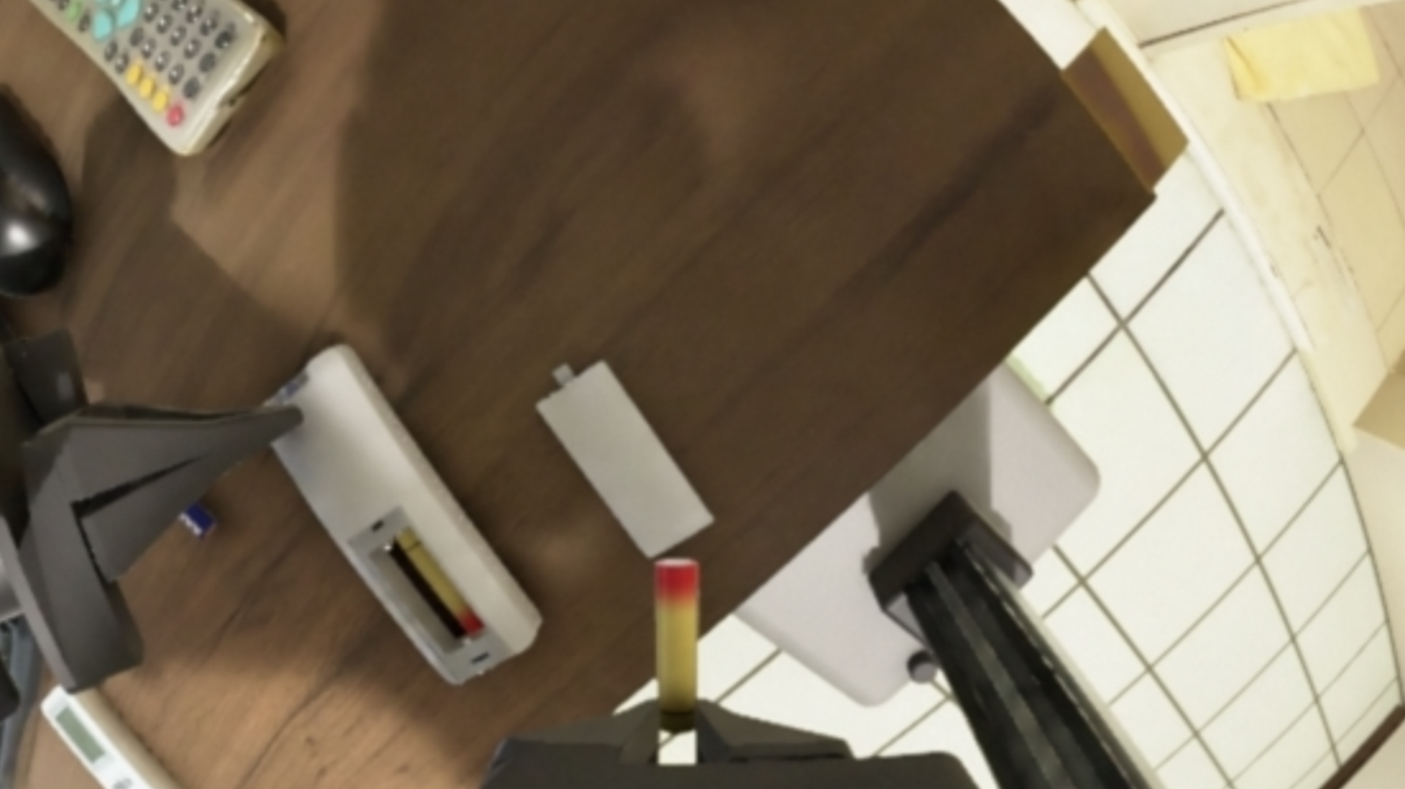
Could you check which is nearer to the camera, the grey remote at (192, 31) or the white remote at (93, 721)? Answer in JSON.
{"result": "grey remote"}
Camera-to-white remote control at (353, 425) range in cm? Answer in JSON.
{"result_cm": 21.0}
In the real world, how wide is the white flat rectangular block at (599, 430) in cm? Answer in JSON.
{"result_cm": 2.7}
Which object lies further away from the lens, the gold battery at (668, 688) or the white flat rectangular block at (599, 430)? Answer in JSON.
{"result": "white flat rectangular block"}
